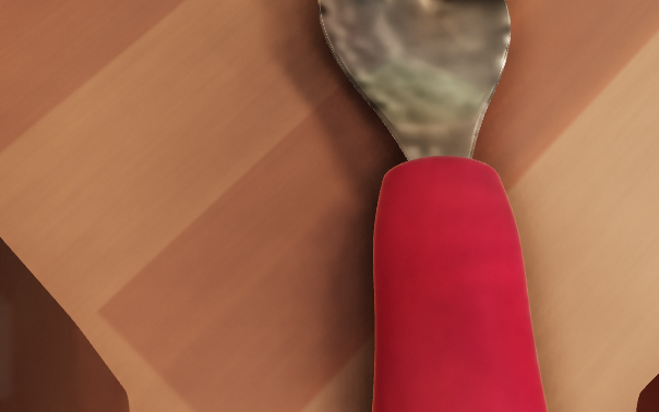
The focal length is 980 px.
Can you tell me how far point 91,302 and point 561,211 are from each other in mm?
67

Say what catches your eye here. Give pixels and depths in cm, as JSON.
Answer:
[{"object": "red handled utensil", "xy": [438, 312], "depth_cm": 11.8}]

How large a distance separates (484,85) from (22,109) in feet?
0.231

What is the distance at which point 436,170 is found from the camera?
5.13 inches

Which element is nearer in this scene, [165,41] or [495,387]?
[495,387]

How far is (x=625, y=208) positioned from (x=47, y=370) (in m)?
0.098

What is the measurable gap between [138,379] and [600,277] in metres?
0.064

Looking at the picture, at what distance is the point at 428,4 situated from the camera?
15.2 centimetres

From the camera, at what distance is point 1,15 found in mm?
157

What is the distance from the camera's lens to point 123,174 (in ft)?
0.475

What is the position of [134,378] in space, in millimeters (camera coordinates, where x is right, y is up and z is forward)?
(-26, -23, 133)

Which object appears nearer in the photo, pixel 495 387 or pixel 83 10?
pixel 495 387

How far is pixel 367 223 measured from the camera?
0.140 meters

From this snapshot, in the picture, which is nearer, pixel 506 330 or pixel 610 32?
pixel 506 330

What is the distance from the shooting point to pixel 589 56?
15.0cm

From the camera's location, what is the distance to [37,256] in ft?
0.460

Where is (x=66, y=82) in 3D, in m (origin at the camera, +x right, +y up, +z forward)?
(-0.041, 0.019, 0.152)

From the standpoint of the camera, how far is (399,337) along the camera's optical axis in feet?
0.389
